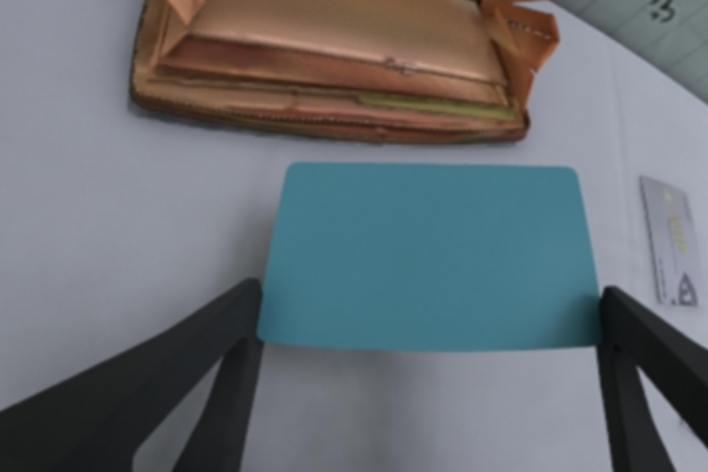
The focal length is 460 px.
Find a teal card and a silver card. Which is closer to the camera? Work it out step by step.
Teal card: at (527, 281), depth ≈ 11.3 cm
Silver card: at (658, 198), depth ≈ 27.9 cm
Depths: 11.3 < 27.9
Closer to the camera: teal card
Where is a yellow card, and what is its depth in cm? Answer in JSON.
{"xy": [408, 102], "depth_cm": 21.5}
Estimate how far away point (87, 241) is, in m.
0.136
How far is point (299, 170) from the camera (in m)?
0.132
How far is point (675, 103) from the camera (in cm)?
35.1
